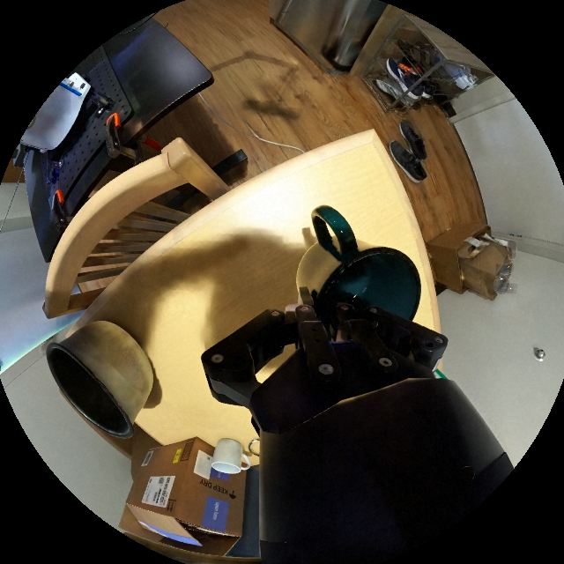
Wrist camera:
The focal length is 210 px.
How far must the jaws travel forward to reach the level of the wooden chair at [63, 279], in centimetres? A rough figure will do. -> That'd be 7 cm.
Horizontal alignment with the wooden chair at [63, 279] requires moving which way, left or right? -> It's left for the wooden chair at [63, 279].
